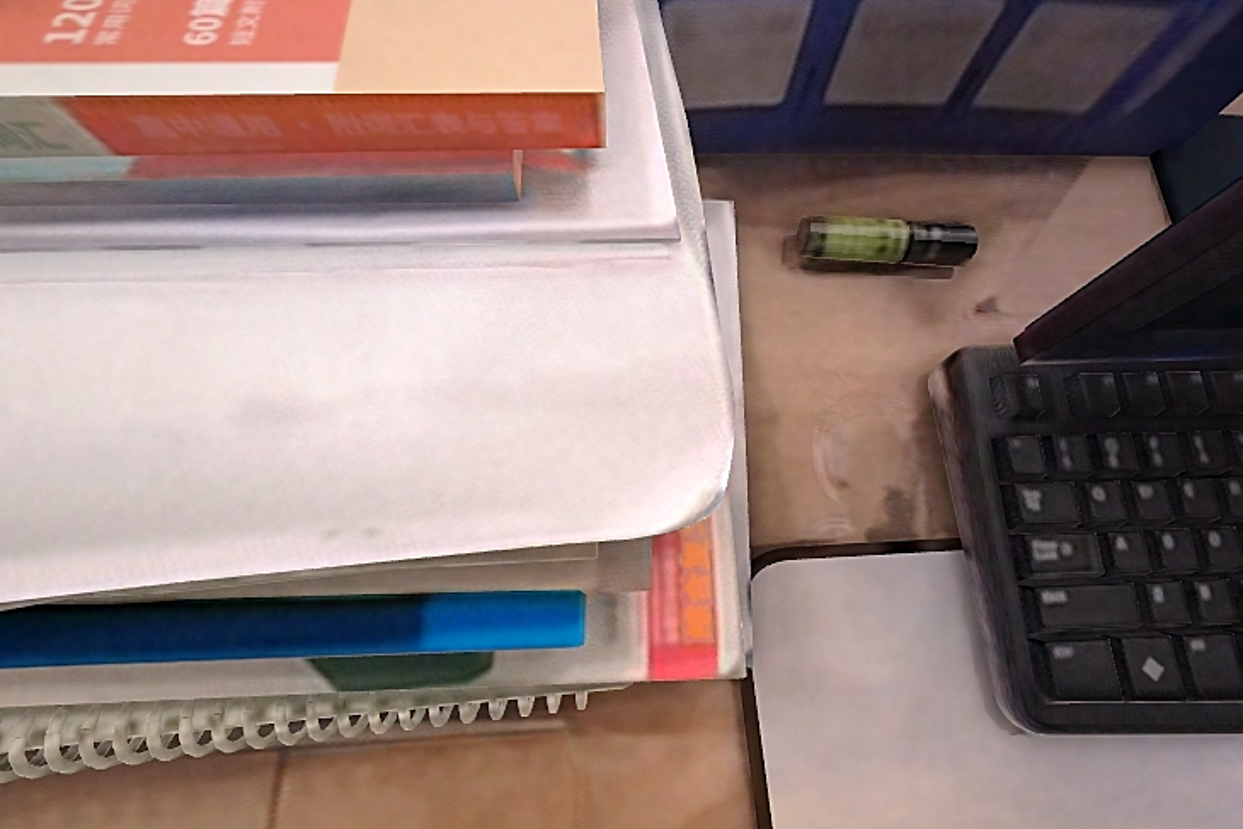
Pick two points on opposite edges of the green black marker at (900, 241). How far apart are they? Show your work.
True size ≈ 5.7 cm
Endpoints: (858, 239), (977, 247)
Apparent size = √((977 − 858)² + (247 − 239)²) = 119 px
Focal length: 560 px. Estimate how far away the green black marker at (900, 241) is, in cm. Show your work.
Distance from the camera = focal length × true size ÷ apparent size = 560 × 5.7 ÷ 119 = 26.8 cm
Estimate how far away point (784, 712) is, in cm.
21.3
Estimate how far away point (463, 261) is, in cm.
13.2
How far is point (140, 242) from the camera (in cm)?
11.8
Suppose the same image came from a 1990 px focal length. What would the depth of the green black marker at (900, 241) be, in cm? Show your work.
Distance from the camera = focal length × true size ÷ apparent size = 1990 × 5.7 ÷ 119 = 95.3 cm
